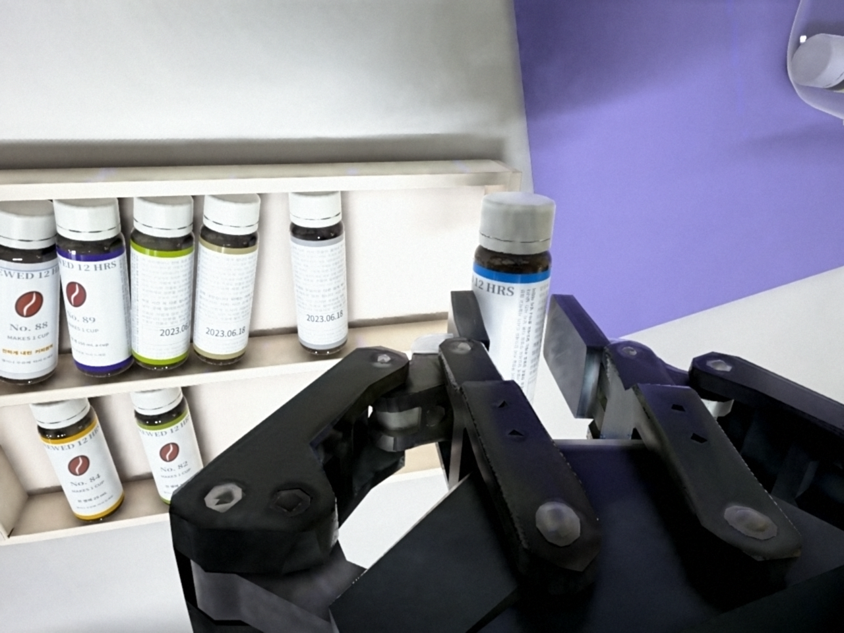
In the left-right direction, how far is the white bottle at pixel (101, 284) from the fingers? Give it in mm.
152 millimetres to the left
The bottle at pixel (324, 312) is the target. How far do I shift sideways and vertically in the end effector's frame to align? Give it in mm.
68 millimetres to the left; 27 millimetres down
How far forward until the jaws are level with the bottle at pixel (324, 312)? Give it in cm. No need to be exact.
7 centimetres
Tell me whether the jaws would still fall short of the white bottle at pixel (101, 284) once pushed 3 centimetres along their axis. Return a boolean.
true
